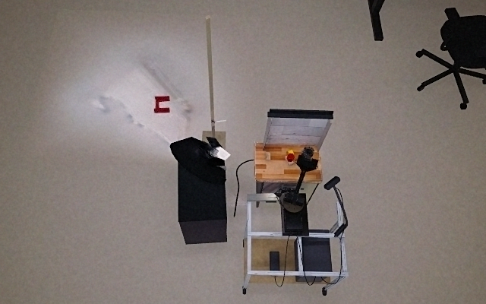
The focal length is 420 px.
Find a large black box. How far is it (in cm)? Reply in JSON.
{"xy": [198, 195], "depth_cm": 243.8}
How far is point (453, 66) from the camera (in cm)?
342.5
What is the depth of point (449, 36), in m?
2.995
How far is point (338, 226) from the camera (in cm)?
243.4
